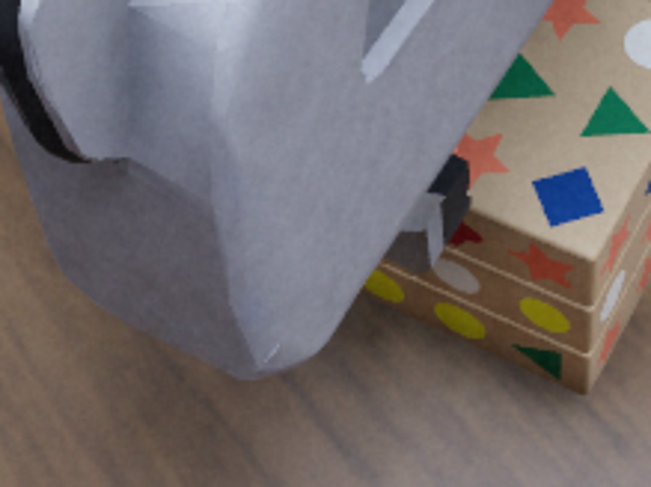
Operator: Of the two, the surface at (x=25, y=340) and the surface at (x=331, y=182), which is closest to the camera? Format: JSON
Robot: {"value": "surface at (x=331, y=182)"}
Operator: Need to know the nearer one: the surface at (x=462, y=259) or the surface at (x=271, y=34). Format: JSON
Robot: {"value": "surface at (x=271, y=34)"}
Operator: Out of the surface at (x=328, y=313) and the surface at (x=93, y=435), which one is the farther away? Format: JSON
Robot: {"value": "surface at (x=93, y=435)"}
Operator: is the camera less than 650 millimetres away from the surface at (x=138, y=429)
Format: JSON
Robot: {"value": true}
